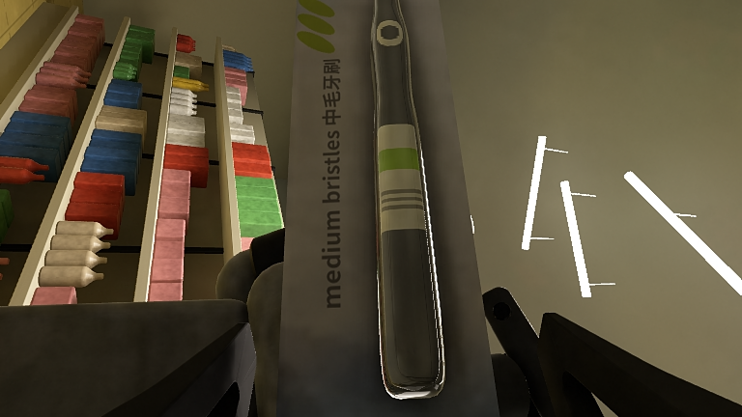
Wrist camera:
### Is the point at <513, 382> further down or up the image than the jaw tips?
down

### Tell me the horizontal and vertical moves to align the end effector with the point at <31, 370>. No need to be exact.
7 inches to the left; 4 inches down

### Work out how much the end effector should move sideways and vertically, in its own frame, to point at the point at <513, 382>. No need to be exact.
4 inches to the right; 8 inches down

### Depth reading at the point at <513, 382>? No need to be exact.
13 inches

